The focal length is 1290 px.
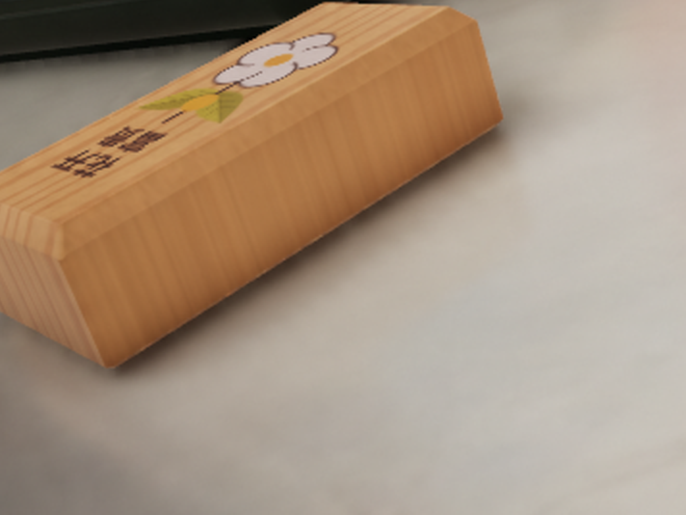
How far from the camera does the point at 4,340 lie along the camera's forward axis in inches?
5.91

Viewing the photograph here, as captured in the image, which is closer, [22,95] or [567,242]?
[567,242]

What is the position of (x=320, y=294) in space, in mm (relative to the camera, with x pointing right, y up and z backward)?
(-2, -4, -136)

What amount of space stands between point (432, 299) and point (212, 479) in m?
0.030

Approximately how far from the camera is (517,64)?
0.180 m

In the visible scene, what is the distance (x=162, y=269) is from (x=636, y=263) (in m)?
0.048

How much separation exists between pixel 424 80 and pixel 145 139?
0.033 metres

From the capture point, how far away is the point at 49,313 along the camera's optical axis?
0.139 metres

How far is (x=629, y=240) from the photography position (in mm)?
126

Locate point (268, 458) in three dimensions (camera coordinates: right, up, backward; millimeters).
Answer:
(-6, -17, -111)

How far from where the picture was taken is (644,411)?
101 millimetres

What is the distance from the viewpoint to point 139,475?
115mm

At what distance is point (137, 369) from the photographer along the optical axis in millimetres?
133

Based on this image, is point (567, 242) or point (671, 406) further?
point (567, 242)

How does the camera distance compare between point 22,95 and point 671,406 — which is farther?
point 22,95

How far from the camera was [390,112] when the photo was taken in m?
0.149

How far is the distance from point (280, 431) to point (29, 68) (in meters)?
0.175
